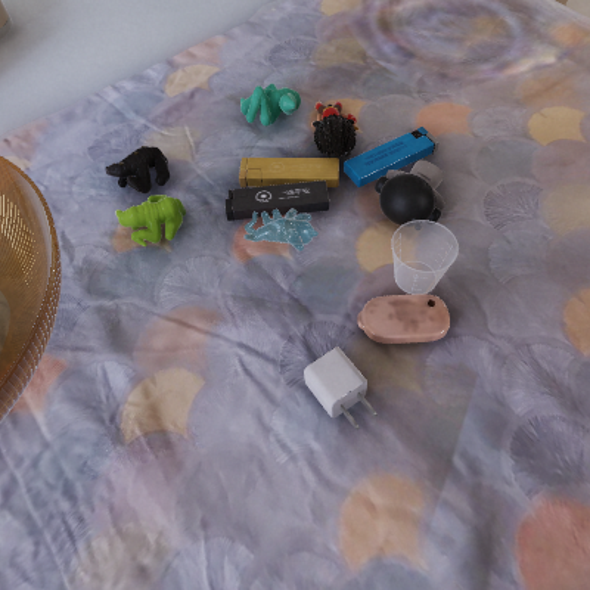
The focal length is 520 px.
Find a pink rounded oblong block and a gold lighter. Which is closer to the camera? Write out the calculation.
Pink rounded oblong block: pixel (409, 326), depth ≈ 33.5 cm
Gold lighter: pixel (282, 173), depth ≈ 41.3 cm
Comparison: 33.5 < 41.3
Answer: pink rounded oblong block
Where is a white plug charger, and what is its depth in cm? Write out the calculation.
Position in the image: (332, 375)
Endpoints: (322, 405), (362, 375)
Size in pixels = √((362 − 322)² + (405 − 375)²) = 50 px
Physical size ≈ 3.0 cm
Distance from the camera = focal length × physical size ÷ size in pixels = 520 × 3.0 ÷ 50 = 31.2 cm
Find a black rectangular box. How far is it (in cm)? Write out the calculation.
Position in the image: (304, 201)
Endpoints: (225, 205), (328, 195)
Size in pixels = √((328 − 225)² + (205 − 195)²) = 103 px
Physical size ≈ 7.9 cm
Distance from the camera = focal length × physical size ÷ size in pixels = 520 × 7.9 ÷ 103 = 39.9 cm
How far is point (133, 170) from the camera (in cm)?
41.1
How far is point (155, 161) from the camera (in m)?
0.42
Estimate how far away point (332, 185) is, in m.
0.41
